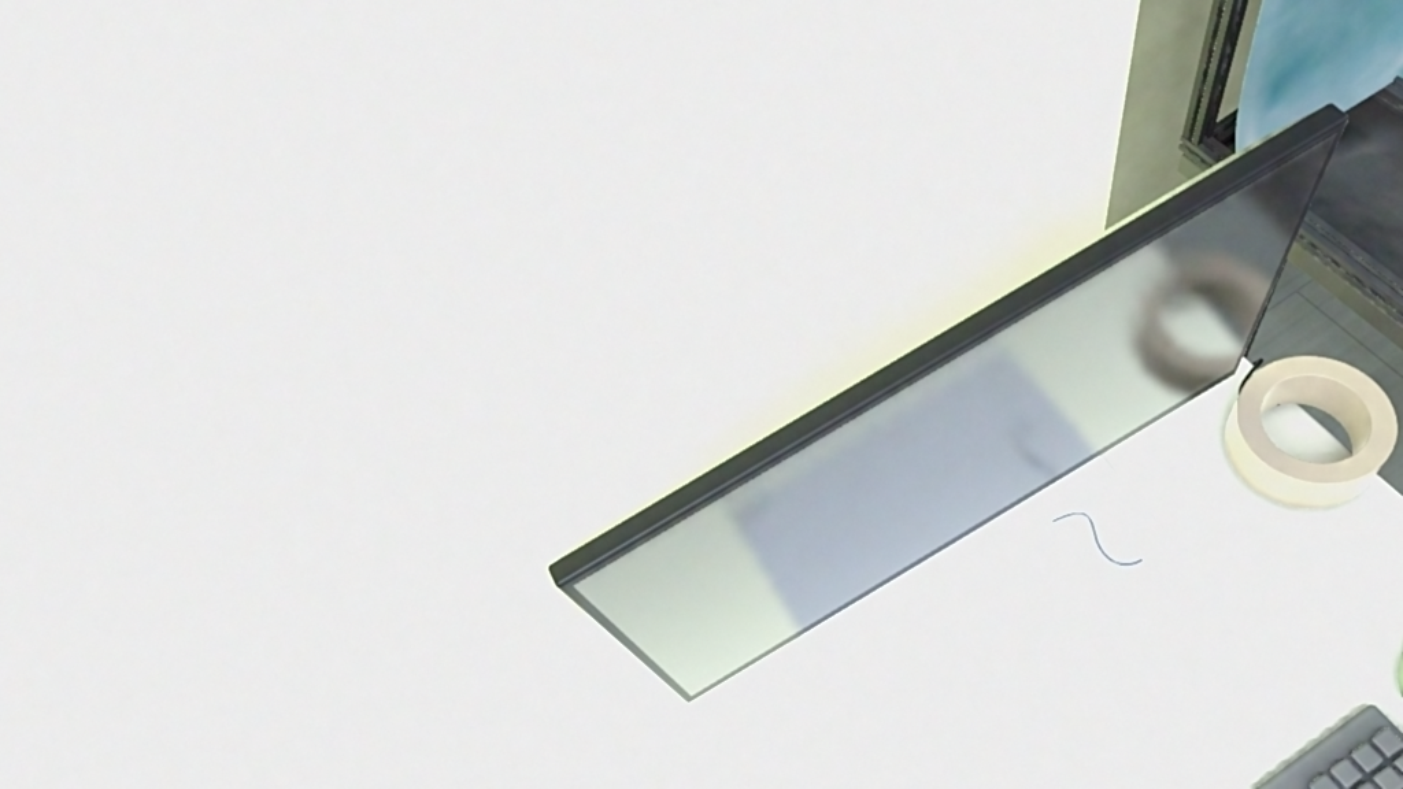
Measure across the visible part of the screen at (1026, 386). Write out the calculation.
Real span ≈ 51.3 cm
Edge pixels: (611, 636), (1302, 221)
Apparent span = sqrt((1302 - 611)^2 + (636 - 221)^2) = 806 px
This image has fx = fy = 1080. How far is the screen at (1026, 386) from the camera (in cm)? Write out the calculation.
Depth = focal length * real span / apparent span = 1080 * 51.3 / 806 = 68.7 cm
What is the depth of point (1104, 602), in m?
0.864
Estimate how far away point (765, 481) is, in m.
0.605
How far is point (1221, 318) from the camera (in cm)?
75.7
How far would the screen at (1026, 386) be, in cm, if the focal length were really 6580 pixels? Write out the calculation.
Depth = focal length * real span / apparent span = 6580 * 51.3 / 806 = 418.8 cm
